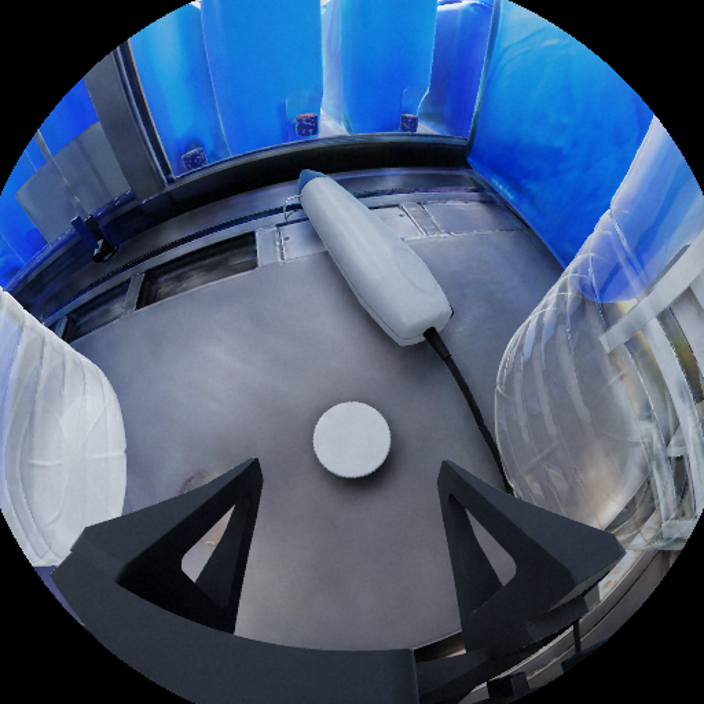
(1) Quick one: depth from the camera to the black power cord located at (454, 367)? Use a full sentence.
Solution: The picture puts the black power cord located at (454, 367) at a depth of 6.2 inches.
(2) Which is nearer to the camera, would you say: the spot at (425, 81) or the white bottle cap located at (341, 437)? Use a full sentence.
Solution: Depth-wise, of the spot at (425, 81) and the white bottle cap located at (341, 437), the nearer is the white bottle cap located at (341, 437).
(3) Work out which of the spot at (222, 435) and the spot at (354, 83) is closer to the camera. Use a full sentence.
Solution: Of the spot at (222, 435) and the spot at (354, 83), the lower depth value goes to the spot at (222, 435).
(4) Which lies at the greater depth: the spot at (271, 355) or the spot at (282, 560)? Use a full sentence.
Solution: For the spot at (271, 355) versus the spot at (282, 560), the deeper object is the spot at (271, 355).
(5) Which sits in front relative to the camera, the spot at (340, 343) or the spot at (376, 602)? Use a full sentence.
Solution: Between the spot at (340, 343) and the spot at (376, 602), the lens is nearest to the spot at (376, 602).
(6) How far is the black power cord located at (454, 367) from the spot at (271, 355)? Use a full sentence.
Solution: The straight-line distance between the black power cord located at (454, 367) and the spot at (271, 355) is 5.0 inches.
